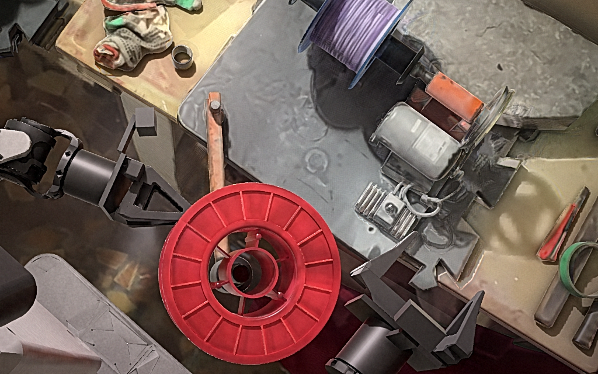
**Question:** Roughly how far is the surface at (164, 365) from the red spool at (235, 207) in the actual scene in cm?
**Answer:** 92

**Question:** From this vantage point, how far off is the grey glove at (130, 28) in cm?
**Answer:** 129

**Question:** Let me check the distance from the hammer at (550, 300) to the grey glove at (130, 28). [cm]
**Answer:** 77

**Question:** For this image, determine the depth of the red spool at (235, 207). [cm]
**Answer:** 92

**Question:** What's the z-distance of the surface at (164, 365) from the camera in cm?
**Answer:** 174

